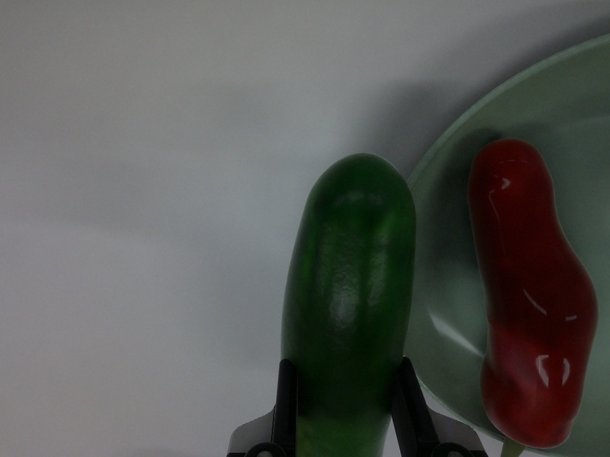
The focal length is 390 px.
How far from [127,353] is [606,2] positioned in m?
0.316

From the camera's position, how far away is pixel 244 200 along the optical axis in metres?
0.206

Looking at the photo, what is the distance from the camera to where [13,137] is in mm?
217

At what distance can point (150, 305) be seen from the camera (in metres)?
0.245

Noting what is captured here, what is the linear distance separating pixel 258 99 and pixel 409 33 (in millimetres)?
73

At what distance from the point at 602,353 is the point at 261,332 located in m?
0.184

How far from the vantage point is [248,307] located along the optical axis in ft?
0.760

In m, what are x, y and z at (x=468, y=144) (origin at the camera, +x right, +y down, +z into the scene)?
(0.070, -0.036, 0.165)

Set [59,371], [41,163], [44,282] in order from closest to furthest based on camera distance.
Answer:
[41,163], [44,282], [59,371]

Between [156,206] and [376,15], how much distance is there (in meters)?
0.148

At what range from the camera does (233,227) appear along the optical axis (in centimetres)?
21.3

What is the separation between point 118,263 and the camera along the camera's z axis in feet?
0.777

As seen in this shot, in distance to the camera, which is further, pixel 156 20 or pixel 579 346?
pixel 156 20

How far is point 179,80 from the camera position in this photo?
18.8 centimetres

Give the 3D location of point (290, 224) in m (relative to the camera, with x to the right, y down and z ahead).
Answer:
(-0.008, -0.002, 0.206)

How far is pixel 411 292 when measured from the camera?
0.427 feet

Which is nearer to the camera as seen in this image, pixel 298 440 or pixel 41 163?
pixel 298 440
